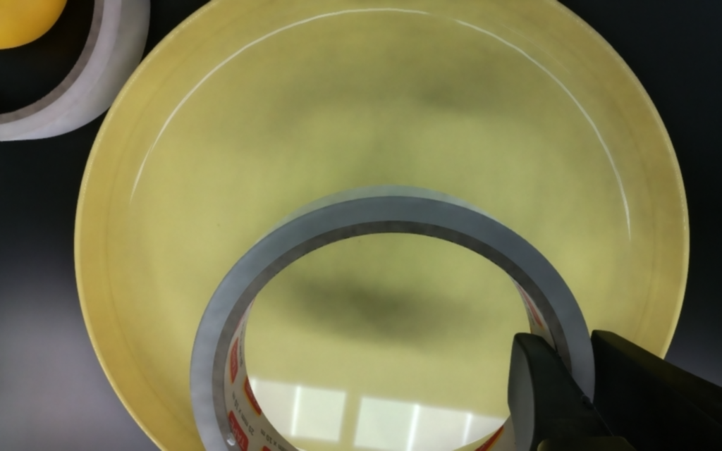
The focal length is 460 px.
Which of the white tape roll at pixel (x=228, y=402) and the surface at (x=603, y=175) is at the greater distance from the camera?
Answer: The surface at (x=603, y=175).
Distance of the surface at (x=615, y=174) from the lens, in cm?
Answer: 14.7 cm.
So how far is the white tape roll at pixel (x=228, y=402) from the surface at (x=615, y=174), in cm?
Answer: 13.2 cm.
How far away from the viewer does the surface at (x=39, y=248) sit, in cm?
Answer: 16.0 cm.
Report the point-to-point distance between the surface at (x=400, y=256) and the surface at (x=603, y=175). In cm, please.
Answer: 7.0 cm.
